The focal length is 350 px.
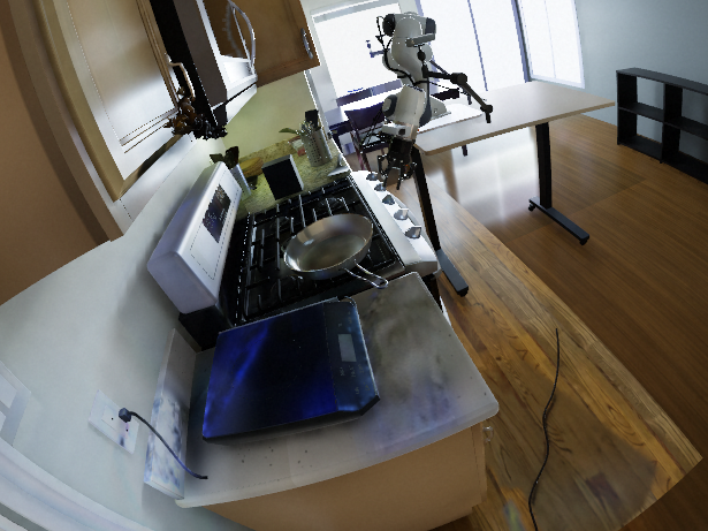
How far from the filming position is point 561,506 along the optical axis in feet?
3.113

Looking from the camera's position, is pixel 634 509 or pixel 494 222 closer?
pixel 634 509

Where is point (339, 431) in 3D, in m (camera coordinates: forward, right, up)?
(0.594, -0.031, -0.300)

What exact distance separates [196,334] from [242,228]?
56.2 cm

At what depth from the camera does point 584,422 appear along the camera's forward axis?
3.828 feet

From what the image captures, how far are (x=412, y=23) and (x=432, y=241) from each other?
4.659ft

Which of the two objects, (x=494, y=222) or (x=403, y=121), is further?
(x=494, y=222)

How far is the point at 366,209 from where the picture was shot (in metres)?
1.167

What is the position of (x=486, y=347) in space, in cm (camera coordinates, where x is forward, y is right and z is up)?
(167.0, 66.3, -42.1)

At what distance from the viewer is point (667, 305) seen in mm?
1364

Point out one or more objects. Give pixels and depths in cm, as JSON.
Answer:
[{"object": "microwave door", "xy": [222, 78], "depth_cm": 56.5}, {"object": "steel frying pan", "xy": [341, 251], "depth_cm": 100.0}, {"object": "gas stove", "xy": [321, 215], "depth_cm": 126.0}, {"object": "metal utensil holder", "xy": [306, 144], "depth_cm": 169.4}, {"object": "salt box", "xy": [286, 177], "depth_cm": 150.9}, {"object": "cabinet door", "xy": [142, 101], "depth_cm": 39.2}]

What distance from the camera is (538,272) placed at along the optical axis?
1932 mm

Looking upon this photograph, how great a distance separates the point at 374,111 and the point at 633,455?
2.974 m

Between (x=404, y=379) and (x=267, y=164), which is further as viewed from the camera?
(x=267, y=164)

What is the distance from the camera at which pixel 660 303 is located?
1.397 m

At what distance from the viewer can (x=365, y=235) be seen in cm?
101.5

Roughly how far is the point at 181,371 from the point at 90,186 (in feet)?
2.058

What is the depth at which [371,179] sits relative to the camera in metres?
1.396
